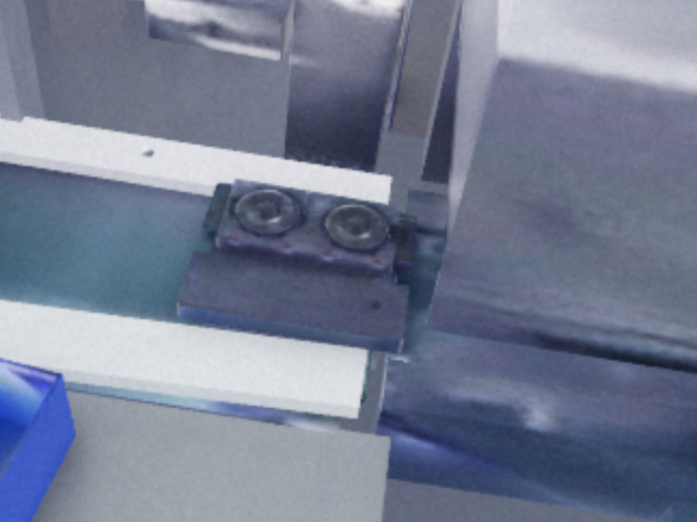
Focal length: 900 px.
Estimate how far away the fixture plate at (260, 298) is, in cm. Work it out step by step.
Real size: about 13.2 cm
Opposite edges: (209, 250), (394, 280)
Apparent size = sqrt((394 - 209)^2 + (280 - 250)^2) = 187 px
Distance = focal length * real size / apparent size = 900 * 13.2 / 187 = 63.5 cm
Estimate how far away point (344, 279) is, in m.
0.631
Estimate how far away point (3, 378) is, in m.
0.518
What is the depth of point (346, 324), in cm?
60.4
